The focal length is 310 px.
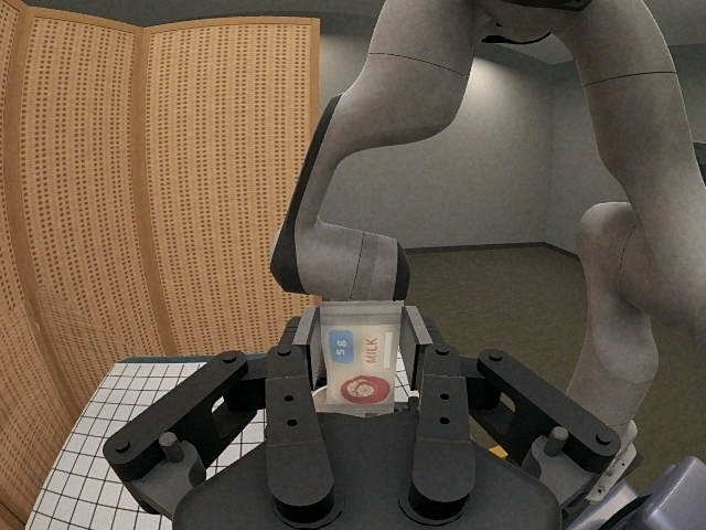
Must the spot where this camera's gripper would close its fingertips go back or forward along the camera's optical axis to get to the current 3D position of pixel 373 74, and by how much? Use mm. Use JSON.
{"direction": "forward", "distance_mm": 120}

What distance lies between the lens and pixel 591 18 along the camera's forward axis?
0.153 m

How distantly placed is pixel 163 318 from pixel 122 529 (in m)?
0.999

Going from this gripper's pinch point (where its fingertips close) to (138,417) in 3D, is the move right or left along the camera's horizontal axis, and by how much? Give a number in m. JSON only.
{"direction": "left", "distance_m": 0.062}

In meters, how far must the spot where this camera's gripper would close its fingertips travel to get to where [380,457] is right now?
0.082

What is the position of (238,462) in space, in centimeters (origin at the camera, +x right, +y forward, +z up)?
(-2.6, 5.9, -4.5)

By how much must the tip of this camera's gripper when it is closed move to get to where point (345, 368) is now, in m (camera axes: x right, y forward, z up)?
(-0.007, 0.004, -0.020)

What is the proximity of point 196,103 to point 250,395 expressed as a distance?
1.151 meters

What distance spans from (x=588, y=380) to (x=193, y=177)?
1199mm

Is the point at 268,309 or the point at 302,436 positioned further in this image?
the point at 268,309

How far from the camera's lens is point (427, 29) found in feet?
0.727

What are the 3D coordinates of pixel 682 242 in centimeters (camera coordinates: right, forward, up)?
(27.6, 16.0, 1.9)

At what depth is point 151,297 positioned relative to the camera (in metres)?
1.048

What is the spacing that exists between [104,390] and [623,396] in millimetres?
880

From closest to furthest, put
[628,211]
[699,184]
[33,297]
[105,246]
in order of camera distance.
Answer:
1. [699,184]
2. [628,211]
3. [33,297]
4. [105,246]

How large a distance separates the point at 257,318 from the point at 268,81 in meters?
0.923

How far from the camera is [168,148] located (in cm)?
93.6

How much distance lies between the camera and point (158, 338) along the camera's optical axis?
42.90 inches

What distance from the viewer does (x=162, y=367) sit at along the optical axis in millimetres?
596

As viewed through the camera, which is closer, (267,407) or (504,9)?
(267,407)

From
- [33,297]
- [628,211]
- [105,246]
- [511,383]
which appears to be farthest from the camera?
[105,246]

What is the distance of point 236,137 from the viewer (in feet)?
3.297

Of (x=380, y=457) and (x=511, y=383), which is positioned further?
(x=511, y=383)

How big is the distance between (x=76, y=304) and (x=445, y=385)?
1.117m

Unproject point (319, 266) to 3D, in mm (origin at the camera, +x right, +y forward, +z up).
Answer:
(-40, 369, -2)

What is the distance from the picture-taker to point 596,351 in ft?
0.905

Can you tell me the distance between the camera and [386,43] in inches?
9.57
